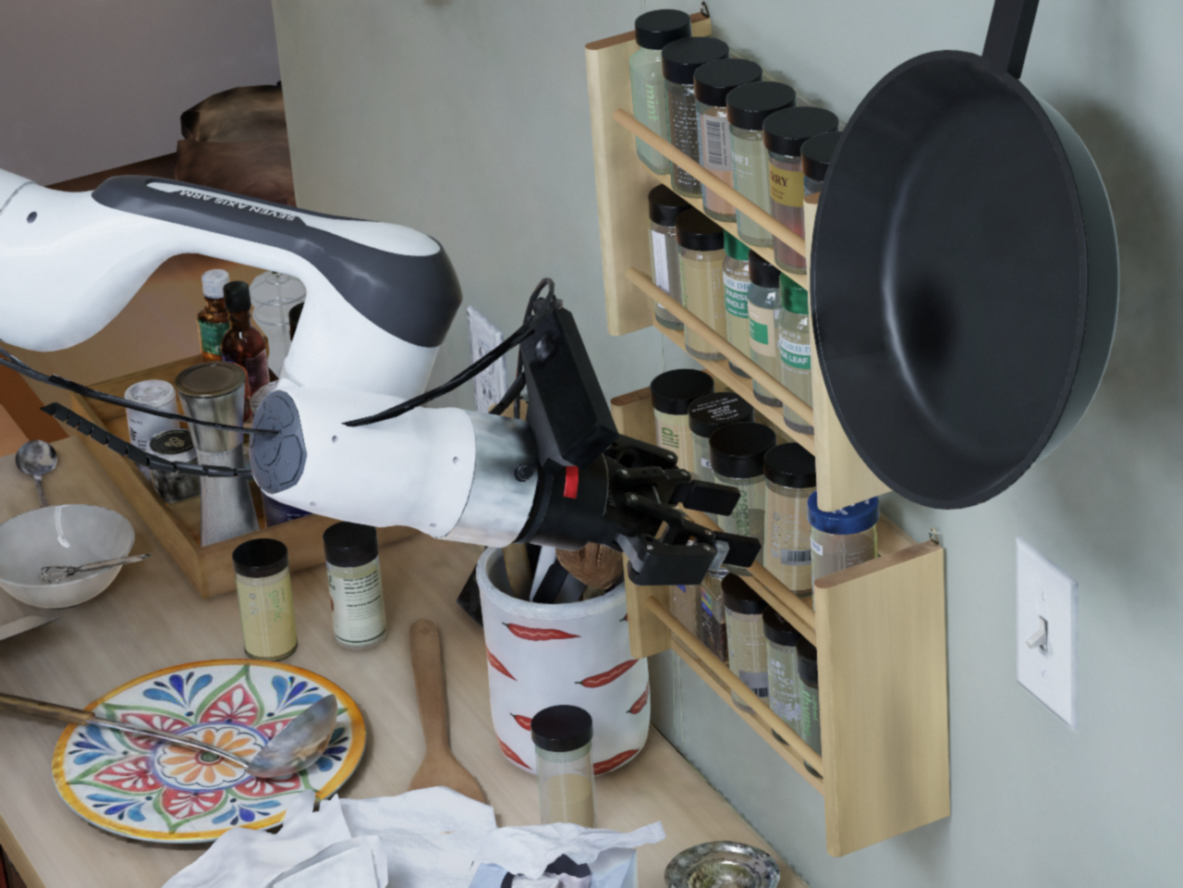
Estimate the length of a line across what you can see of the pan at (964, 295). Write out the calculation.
Actual size: about 25.2 cm
Opposite edges: (889, 72), (1028, 468)
Size in pixels = sqrt((1028 - 889)^2 + (468 - 72)^2) = 420 px
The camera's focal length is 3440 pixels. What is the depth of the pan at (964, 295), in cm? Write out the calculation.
Depth = focal length * actual size / size in pixels = 3440 * 25.2 / 420 = 206.4 cm
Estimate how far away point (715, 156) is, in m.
2.373
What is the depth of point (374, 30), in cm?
314.0
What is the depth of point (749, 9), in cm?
242.8
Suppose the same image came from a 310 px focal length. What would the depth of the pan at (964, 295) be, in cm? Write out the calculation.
Depth = focal length * actual size / size in pixels = 310 * 25.2 / 420 = 18.6 cm
